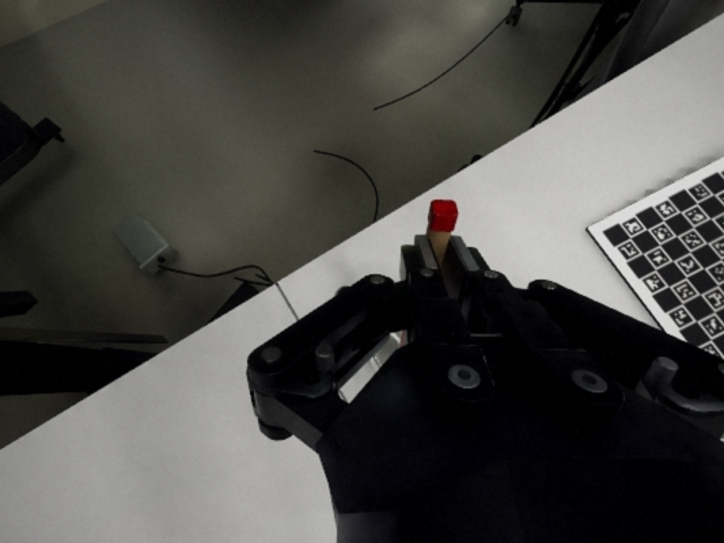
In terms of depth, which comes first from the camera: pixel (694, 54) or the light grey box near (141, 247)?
pixel (694, 54)

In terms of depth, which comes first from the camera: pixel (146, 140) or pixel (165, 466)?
pixel (165, 466)

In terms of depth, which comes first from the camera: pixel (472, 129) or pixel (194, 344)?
pixel (194, 344)

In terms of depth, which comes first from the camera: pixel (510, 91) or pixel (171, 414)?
pixel (171, 414)

